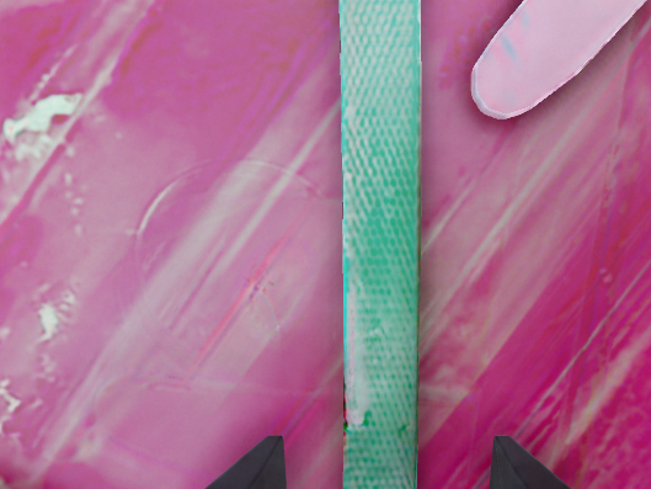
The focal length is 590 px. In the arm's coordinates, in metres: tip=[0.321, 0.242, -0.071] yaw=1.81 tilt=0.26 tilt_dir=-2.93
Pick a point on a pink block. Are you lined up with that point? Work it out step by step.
Pink block: at (551, 33)
Spot straight below the gripper: (388, 439)
Gap right in the picture ~ 0.029 m
Gap up in the picture ~ 0.079 m
Picture right, in the arm's axes = (cos(yaw), sin(yaw)) = (cos(1.81), sin(1.81)) = (-0.237, 0.972)
Picture up, in the arm's axes = (-sin(yaw), cos(yaw)) = (-0.972, -0.237)
Move = gap right * picture right + gap up * picture up = 0.029 * (-0.237, 0.972) + 0.079 * (-0.972, -0.237) = (-0.084, 0.009) m
Goal = tip + move = (0.321, 0.242) + (-0.084, 0.009) = (0.237, 0.251) m
Distance to move = sqrt((-0.084)**2 + 0.009**2) = 0.084 m
Lined up (within 0.02 m)? 0.084 >= 0.02, so no
